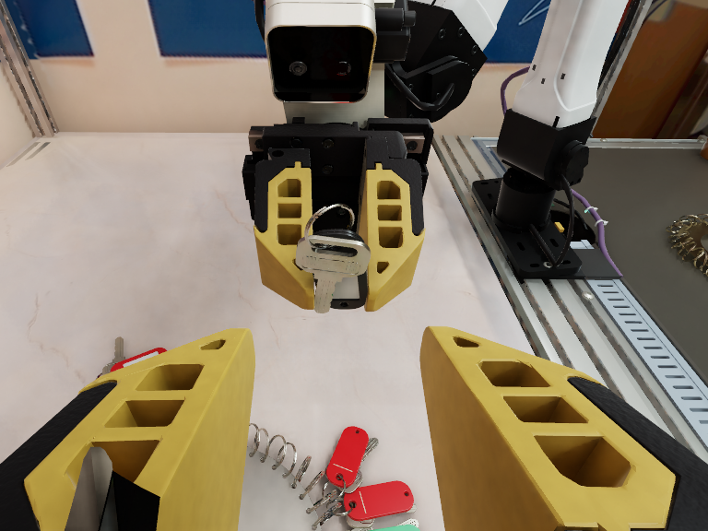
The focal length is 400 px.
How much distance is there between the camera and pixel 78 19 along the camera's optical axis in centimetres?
62.1

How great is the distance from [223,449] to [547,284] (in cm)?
49.7

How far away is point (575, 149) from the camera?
43.6 cm

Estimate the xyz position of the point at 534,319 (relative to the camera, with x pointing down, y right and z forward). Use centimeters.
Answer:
(5.7, 18.9, 44.6)

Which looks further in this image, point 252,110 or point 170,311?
point 252,110

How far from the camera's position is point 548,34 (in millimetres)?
398

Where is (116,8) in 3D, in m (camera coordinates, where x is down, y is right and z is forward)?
(-0.410, -0.381, 0.617)

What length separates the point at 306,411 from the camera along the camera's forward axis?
34.2 centimetres

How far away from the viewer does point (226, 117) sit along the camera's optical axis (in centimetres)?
74.2

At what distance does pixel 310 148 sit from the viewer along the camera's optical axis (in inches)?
7.92

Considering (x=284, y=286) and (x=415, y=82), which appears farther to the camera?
(x=415, y=82)

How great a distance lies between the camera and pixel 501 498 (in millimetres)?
63

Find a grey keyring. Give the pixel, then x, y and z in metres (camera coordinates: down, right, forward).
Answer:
(284, 510), at (0.169, -0.049, 0.275)

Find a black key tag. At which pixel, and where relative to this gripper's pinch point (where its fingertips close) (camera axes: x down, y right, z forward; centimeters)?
(323,255), offset (-2.5, -0.7, 3.9)

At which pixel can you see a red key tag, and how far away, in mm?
(382, 493), 293 mm

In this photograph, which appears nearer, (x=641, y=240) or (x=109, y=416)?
(x=109, y=416)

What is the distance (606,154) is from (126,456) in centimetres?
88.3

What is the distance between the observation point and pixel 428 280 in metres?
0.48

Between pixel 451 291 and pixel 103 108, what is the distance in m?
0.70

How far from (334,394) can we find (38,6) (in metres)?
0.76
